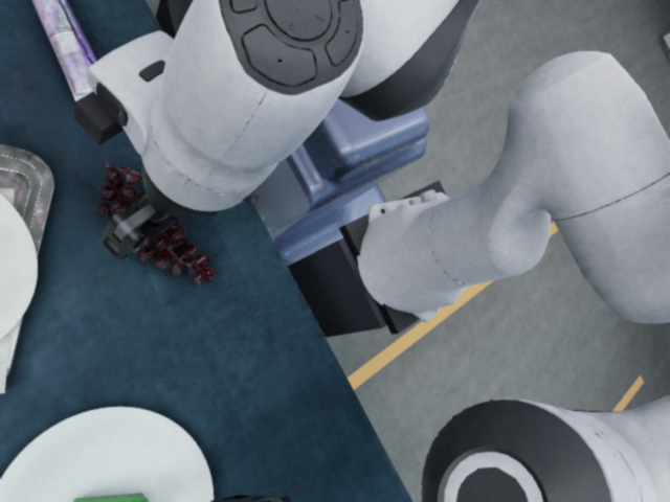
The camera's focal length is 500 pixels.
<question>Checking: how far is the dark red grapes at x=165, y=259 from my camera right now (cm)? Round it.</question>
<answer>Approximately 55 cm</answer>
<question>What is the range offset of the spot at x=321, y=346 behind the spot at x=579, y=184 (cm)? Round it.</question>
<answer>Approximately 24 cm</answer>
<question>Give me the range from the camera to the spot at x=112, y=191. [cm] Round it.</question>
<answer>Approximately 54 cm</answer>
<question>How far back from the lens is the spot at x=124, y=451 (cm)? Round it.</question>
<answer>Approximately 52 cm</answer>
